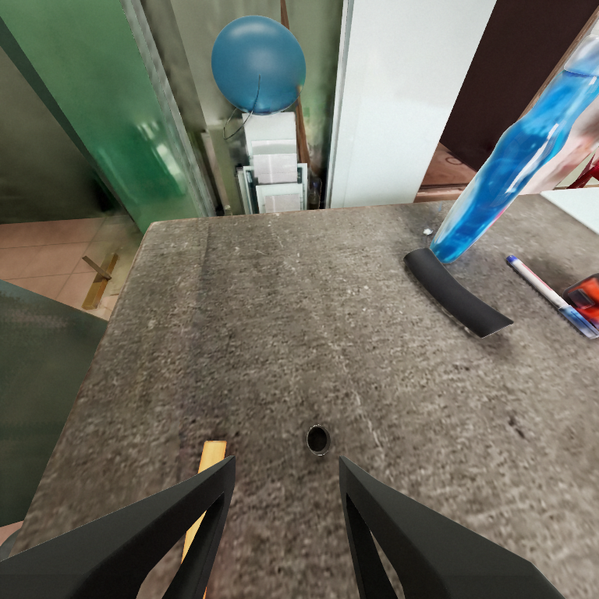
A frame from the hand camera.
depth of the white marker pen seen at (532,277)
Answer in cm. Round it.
Its depth is about 28 cm.
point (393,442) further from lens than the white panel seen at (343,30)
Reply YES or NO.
NO.
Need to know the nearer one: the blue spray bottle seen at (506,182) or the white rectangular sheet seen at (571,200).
The blue spray bottle sits closer.
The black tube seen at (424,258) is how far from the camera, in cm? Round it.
Looks like 27 cm.
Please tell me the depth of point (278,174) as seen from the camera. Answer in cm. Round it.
Looks like 113 cm.
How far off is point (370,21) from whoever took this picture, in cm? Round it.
About 72 cm from the camera.
